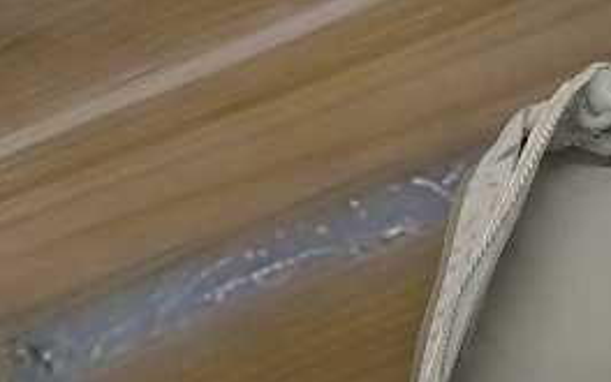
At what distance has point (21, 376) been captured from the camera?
0.855ft

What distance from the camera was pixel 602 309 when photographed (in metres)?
0.187

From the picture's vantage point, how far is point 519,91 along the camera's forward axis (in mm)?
257

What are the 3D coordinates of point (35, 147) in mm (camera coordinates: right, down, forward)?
(-103, -17, 322)

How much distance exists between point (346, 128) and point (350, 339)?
7.5cm

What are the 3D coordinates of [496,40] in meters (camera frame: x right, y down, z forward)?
(0.063, -0.050, 0.272)

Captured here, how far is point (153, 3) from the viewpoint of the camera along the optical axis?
350mm

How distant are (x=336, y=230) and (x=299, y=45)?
85 mm

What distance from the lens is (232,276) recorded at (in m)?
0.255

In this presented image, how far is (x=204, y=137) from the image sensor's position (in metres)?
0.293

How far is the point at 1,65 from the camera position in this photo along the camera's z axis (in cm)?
36.2

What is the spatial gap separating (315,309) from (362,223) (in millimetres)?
30

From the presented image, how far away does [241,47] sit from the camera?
31.4cm

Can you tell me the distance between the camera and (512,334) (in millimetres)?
191

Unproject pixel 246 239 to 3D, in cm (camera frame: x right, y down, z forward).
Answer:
(-1.8, 1.5, 26.1)
